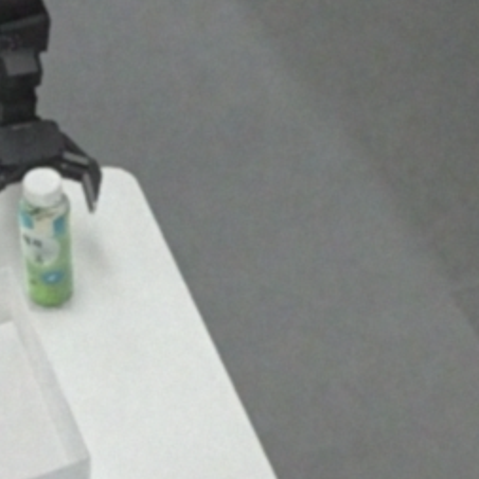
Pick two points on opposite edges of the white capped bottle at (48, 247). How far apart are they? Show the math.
Real span: about 5.6 cm
Edge pixels: (22, 250), (73, 246)
Apparent span = sqrt((73 - 22)^2 + (250 - 246)^2) = 51 px
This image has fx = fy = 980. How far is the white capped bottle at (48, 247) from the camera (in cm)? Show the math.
Distance from the camera = focal length * real span / apparent span = 980 * 5.6 / 51 = 107.6 cm
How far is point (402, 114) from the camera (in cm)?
273.7
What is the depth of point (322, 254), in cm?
233.8
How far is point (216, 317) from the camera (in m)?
2.180
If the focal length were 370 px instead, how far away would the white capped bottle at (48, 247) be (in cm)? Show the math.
Distance from the camera = focal length * real span / apparent span = 370 * 5.6 / 51 = 40.6 cm
